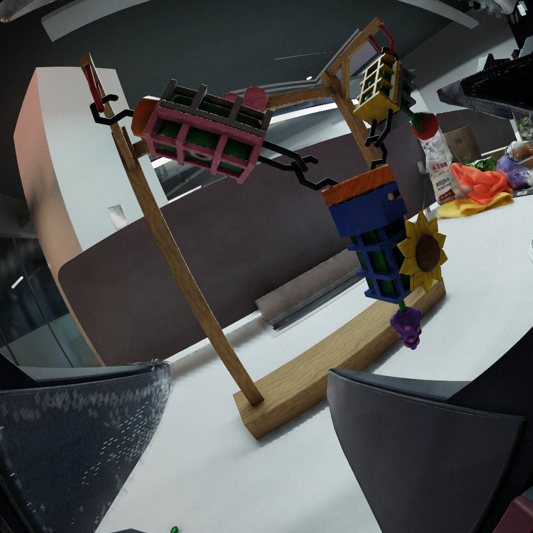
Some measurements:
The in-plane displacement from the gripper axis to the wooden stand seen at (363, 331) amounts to 130 mm to the right and 28 mm down.
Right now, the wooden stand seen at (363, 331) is 260 mm from the gripper tips.
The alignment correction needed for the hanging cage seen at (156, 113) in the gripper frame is 52 mm to the left and 124 mm up.
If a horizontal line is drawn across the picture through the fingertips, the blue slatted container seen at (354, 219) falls above it.
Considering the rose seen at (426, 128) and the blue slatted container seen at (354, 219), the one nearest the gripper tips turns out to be the blue slatted container.
